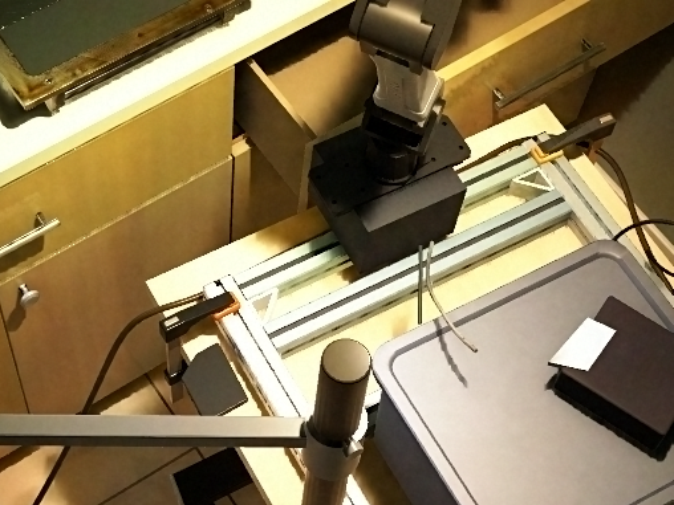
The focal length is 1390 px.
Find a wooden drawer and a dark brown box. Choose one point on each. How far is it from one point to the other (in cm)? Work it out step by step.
Wooden drawer: at (90, 176), depth ~ 183.9 cm
Dark brown box: at (606, 353), depth ~ 149.4 cm
Difference across the image ~ 63.0 cm
Depth difference = 183.9 - 149.4 = 34.5 cm
Distance = sqrt(difference across the image**2 + depth difference**2) = sqrt(63.0**2 + 34.5**2) = 71.8 cm
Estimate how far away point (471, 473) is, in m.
1.48
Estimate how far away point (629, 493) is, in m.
1.47
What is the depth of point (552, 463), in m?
1.48
